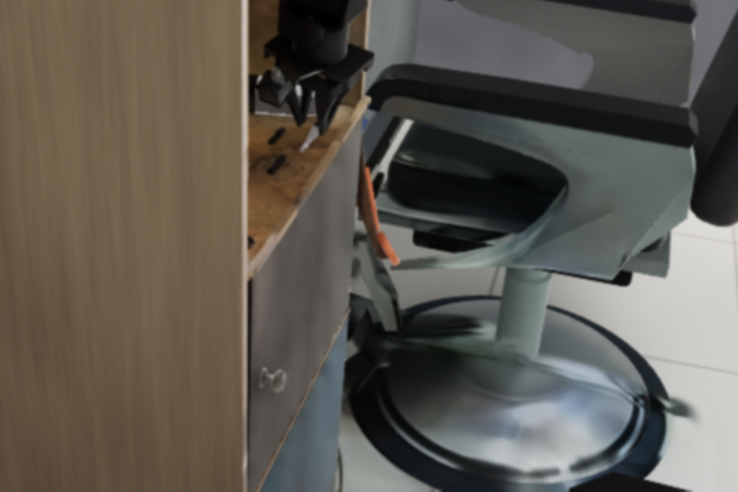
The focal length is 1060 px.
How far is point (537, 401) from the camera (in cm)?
207.3
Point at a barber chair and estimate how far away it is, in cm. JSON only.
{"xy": [528, 385], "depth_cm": 210.1}
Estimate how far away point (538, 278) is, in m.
2.057
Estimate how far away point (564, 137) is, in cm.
156.2
